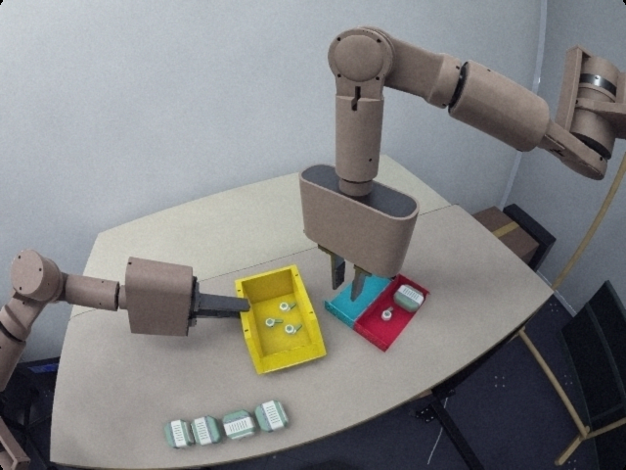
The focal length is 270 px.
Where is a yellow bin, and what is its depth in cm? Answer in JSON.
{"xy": [263, 353], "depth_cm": 43.0}
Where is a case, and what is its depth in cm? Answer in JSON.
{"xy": [414, 299], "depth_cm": 46.9}
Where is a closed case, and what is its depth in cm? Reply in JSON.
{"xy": [205, 436], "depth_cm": 30.2}
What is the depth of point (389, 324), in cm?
45.9
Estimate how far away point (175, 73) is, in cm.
57.3
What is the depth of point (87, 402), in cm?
32.8
